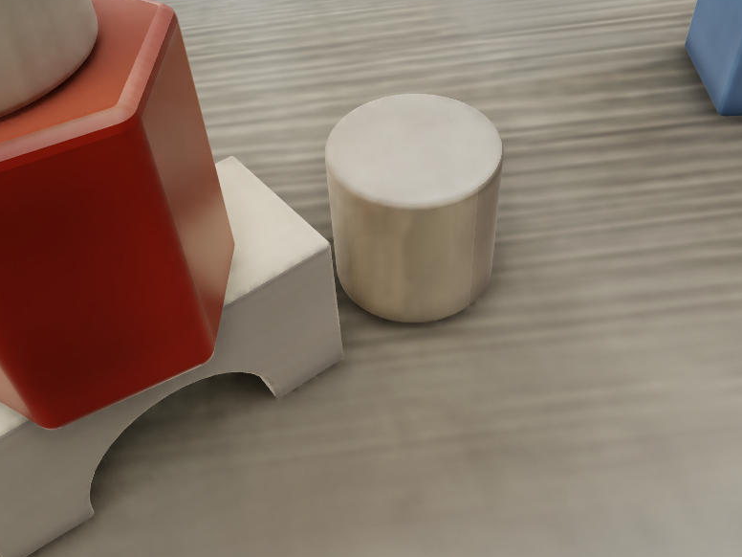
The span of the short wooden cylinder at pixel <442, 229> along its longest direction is 40 millimetres.
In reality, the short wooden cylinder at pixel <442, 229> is 28 millimetres wide.
